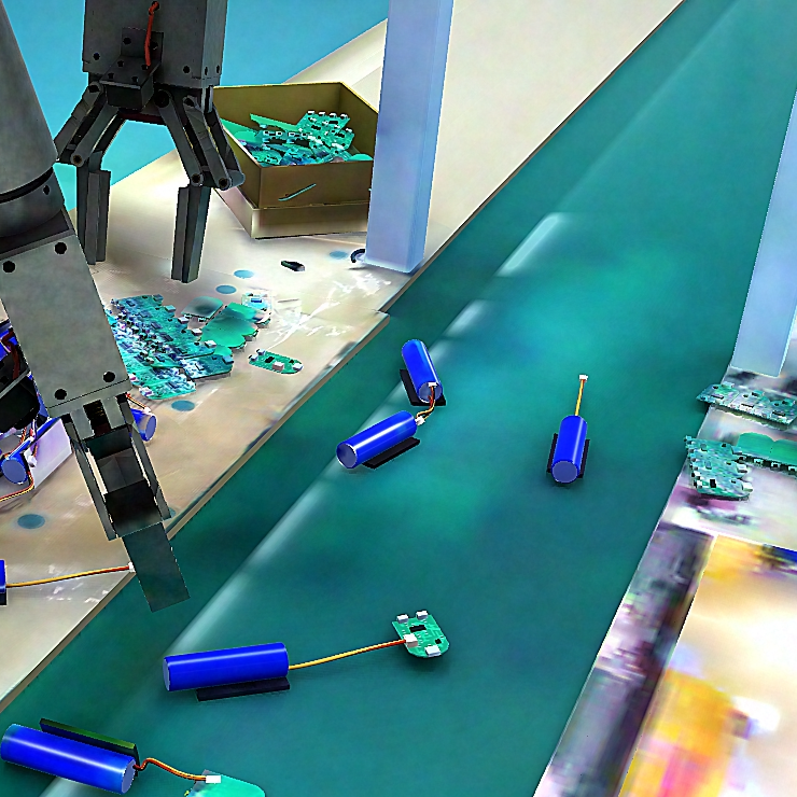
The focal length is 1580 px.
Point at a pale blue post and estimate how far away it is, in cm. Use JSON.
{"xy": [405, 78], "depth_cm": 128.1}
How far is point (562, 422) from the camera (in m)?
1.136
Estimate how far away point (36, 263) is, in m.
0.669
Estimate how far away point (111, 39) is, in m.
0.997
